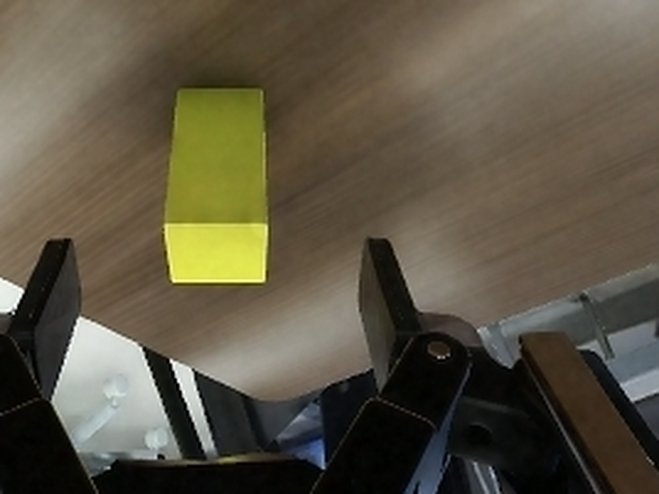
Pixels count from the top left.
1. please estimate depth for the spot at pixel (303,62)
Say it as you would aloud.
Twenty-one centimetres
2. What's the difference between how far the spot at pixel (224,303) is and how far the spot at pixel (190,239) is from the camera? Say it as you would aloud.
Fourteen centimetres
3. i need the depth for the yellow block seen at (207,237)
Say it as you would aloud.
Eighteen centimetres
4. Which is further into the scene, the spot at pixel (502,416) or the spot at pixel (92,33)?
The spot at pixel (92,33)
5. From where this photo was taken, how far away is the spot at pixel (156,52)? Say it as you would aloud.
Twenty centimetres
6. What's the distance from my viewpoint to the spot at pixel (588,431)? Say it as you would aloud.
Twelve centimetres
